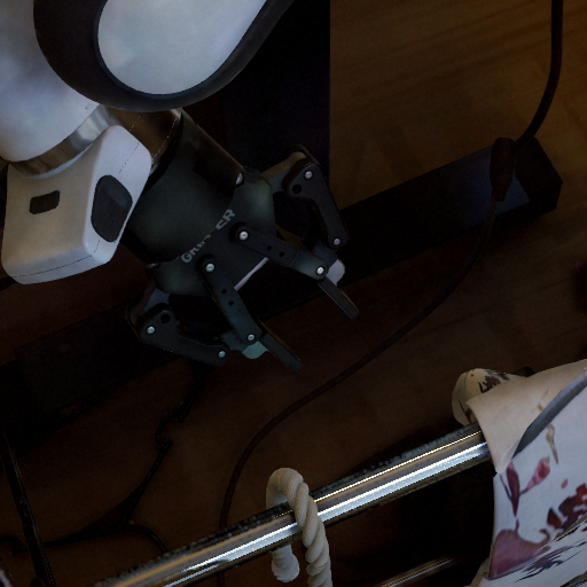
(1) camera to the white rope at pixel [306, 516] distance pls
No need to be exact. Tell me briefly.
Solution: About 93 centimetres from the camera.
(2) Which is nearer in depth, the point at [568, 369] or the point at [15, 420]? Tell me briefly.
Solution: Going with the point at [568, 369].
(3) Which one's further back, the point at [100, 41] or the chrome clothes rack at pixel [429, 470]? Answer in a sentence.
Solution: The chrome clothes rack at pixel [429, 470] is the more distant one.
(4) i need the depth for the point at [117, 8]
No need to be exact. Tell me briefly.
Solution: 75 centimetres.
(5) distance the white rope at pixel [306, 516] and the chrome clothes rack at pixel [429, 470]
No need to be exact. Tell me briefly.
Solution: Roughly 7 centimetres.
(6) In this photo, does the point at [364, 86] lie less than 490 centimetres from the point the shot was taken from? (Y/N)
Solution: Y
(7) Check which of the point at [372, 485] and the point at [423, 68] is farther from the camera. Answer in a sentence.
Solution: The point at [423, 68] is the more distant one.
